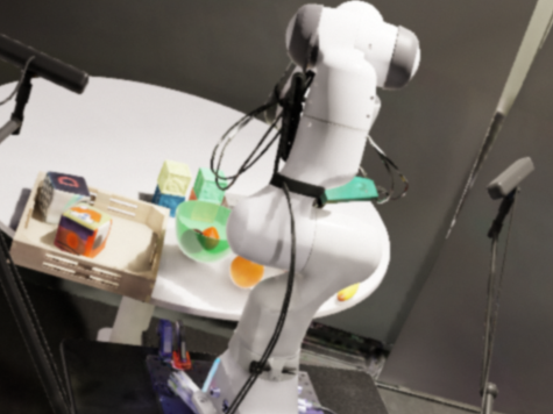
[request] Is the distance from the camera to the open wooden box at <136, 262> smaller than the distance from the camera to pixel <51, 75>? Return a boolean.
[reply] false
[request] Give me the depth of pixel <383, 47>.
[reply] 8.2 feet.
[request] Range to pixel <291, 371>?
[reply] It's 8.4 feet away.
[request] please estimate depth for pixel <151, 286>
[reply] About 9.8 feet.
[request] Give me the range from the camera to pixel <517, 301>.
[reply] Roughly 14.0 feet.
